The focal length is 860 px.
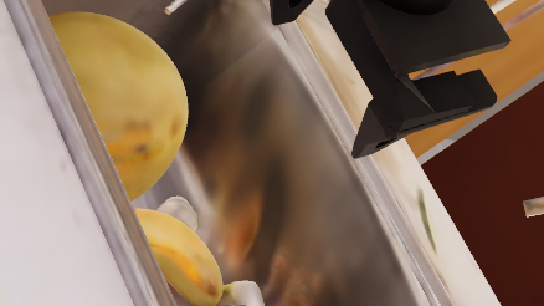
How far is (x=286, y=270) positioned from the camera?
81.5 cm

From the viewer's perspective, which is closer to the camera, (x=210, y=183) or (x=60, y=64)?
(x=60, y=64)

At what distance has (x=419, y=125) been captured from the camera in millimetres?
393

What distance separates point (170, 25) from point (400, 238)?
314 millimetres

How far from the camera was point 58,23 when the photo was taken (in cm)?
69.0

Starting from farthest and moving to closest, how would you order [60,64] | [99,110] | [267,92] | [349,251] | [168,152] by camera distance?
1. [267,92]
2. [349,251]
3. [168,152]
4. [99,110]
5. [60,64]

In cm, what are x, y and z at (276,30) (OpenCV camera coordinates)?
(0.4, -11.8, 84.0)

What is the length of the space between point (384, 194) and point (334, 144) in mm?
64

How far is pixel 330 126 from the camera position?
802 millimetres

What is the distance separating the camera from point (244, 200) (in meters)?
0.845

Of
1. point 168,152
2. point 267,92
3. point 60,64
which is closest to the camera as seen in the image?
point 60,64

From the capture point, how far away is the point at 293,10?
49.0 centimetres

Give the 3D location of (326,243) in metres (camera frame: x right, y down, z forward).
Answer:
(0.050, 0.083, 0.796)

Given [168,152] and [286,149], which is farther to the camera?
[286,149]

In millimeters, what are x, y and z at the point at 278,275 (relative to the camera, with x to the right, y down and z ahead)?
(6, 116, 819)

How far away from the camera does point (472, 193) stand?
7.651 ft

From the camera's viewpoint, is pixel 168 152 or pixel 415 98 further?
pixel 168 152

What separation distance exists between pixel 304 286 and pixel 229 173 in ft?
0.451

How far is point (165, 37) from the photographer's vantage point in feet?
2.877

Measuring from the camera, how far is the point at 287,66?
2.726 ft

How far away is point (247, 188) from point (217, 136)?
6.4 centimetres

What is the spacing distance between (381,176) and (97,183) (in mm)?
363

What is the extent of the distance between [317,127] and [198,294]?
0.190 metres
